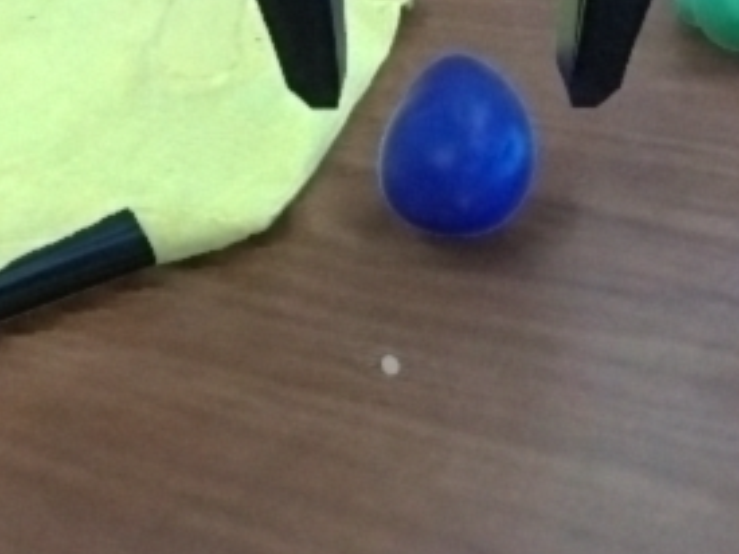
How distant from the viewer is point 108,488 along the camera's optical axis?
14.0cm

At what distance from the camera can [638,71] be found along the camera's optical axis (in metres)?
0.25

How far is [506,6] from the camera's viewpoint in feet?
1.00

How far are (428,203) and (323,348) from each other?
4.0 cm

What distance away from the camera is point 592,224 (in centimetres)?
18.9

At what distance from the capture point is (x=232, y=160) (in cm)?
21.8

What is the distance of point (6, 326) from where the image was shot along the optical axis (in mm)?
174

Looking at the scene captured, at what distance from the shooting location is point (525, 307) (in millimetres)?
167

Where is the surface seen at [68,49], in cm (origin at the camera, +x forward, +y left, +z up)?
(28.3, 11.1, 8.6)

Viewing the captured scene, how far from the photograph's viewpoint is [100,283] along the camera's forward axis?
177 mm

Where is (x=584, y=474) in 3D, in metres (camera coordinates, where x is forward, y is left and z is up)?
(0.134, -0.041, -0.036)

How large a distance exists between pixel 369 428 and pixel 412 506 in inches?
0.75
